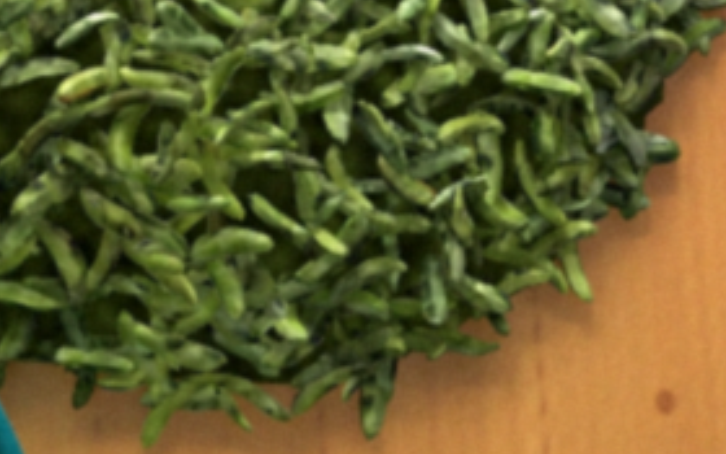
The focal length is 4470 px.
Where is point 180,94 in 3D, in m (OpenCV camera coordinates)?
(-0.101, -0.073, 2.476)

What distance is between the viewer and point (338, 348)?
8.302 feet

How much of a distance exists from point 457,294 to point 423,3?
169 mm

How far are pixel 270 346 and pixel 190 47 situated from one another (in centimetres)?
17.7

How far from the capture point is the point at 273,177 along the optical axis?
2509 mm

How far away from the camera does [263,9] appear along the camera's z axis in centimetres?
249.3

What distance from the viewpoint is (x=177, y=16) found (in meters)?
2.48

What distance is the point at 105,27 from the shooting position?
8.178 ft

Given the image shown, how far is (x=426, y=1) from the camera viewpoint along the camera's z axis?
2.50m

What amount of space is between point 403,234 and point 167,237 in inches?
5.45

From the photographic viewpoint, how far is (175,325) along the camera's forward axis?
2.50 meters

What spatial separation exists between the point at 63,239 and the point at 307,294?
0.14 meters

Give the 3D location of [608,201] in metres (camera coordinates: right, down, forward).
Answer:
(0.140, -0.015, 2.564)

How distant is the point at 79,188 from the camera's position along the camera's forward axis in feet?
8.16

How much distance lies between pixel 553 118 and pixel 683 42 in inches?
3.80

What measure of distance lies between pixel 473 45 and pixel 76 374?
0.29m

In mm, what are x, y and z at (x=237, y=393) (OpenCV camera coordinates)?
(-71, 94, 2526)

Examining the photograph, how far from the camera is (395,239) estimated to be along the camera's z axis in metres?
2.52
